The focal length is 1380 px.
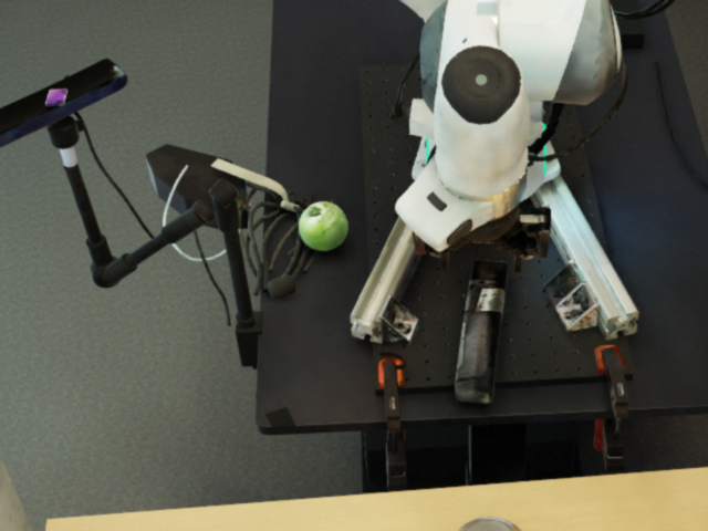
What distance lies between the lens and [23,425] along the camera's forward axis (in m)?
2.571

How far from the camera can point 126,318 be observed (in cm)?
274.4

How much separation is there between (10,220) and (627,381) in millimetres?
1728

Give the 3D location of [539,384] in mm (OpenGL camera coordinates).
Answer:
(217, -139, -1618)

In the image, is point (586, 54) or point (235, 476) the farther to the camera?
point (235, 476)

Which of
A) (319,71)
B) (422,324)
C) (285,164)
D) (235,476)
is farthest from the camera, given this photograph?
(235,476)

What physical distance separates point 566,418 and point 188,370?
1.181 m

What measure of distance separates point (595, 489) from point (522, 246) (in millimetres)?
285

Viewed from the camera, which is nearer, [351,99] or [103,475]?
[351,99]

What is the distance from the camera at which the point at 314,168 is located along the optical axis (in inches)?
75.19

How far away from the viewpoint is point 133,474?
247.7cm

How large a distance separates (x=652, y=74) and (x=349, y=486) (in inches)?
35.55

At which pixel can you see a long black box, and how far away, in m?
(483, 313), 1.649 m

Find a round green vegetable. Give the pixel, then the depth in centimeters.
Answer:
(322, 218), 175.4 centimeters

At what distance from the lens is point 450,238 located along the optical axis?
130.7cm

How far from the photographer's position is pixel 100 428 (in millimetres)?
2554

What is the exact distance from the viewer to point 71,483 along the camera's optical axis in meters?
2.470

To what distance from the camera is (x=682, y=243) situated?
1766 millimetres

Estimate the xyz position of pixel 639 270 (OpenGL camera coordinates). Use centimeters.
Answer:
(36.0, -0.6, -173.8)
